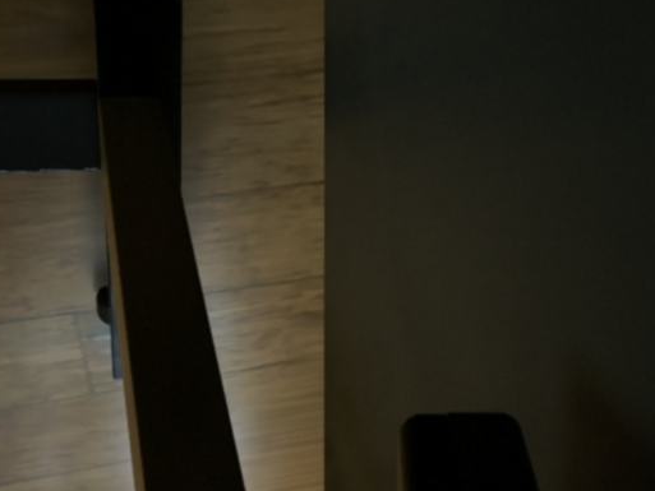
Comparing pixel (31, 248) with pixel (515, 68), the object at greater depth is pixel (31, 248).
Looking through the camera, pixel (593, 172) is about 84mm away.
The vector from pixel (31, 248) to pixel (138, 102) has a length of 301mm.
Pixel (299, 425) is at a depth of 1322mm.
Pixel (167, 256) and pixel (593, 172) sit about 596mm from each other.
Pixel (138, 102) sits 827mm from the camera.
